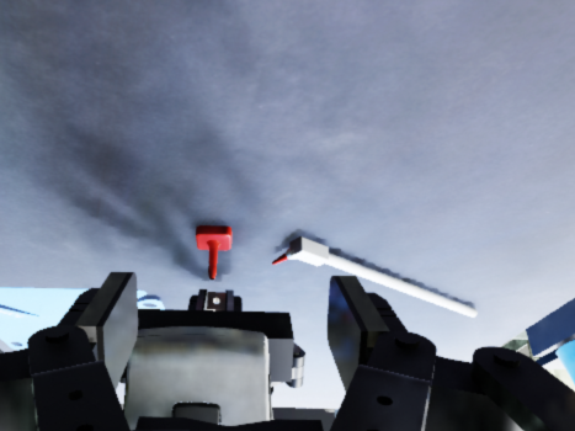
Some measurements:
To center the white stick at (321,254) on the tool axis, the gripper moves 64 mm right and 62 mm down.
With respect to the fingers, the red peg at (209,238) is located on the left.
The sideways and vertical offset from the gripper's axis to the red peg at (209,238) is 18 mm left and 46 mm down.
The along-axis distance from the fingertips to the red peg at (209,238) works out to 212 mm.
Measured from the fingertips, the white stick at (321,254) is 241 mm away.
